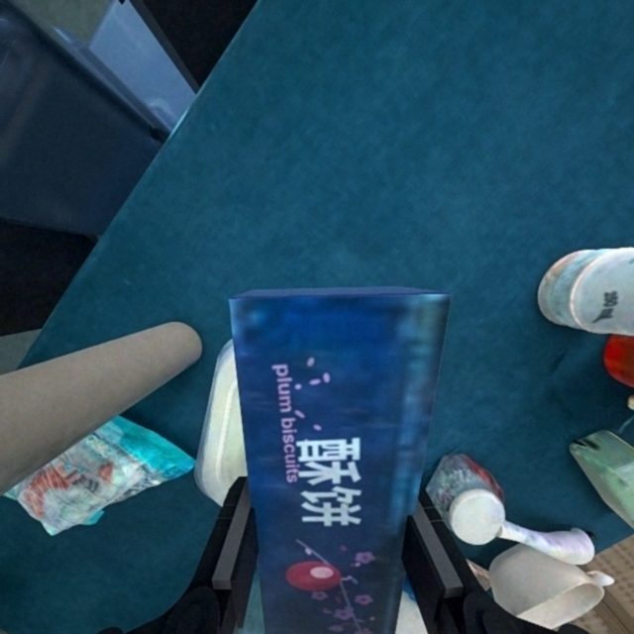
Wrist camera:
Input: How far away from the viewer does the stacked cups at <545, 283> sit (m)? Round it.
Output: 0.19m
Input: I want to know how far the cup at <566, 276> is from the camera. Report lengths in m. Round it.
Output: 0.18m
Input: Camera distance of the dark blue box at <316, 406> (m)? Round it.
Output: 0.06m
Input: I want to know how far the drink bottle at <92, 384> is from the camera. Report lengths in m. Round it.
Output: 0.12m
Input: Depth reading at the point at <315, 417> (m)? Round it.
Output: 0.06m
